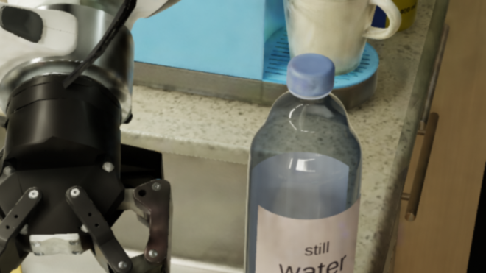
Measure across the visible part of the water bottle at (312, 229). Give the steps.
Real size ≈ 8.0 cm
Endpoints: (245, 226), (357, 232)
Size in pixels = √((357 - 245)² + (232 - 226)²) = 112 px
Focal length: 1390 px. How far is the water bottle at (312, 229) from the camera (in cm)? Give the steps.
Distance = focal length × real size / size in pixels = 1390 × 8.0 / 112 = 99.3 cm
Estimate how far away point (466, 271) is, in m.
1.897
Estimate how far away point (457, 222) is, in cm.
184.9
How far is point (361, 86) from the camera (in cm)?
131.9
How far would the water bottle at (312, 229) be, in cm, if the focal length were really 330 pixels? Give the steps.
Distance = focal length × real size / size in pixels = 330 × 8.0 / 112 = 23.6 cm
